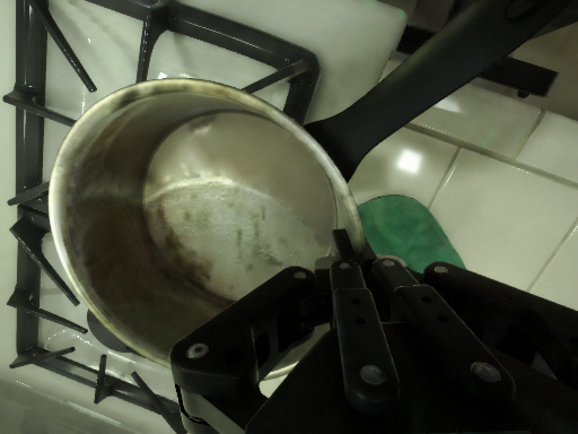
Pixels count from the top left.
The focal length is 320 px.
The extra depth of the burner grate near (287, 64) over the silver saucepan near (133, 175) is 48 mm.
In the depth comparison of the spot at (163, 355) and the spot at (308, 137), the closer one is the spot at (308, 137).
Comparing the spot at (436, 300) and the spot at (64, 229), the smaller distance from the camera belongs to the spot at (436, 300).
The photo places the spot at (305, 135) at a depth of 128 mm.
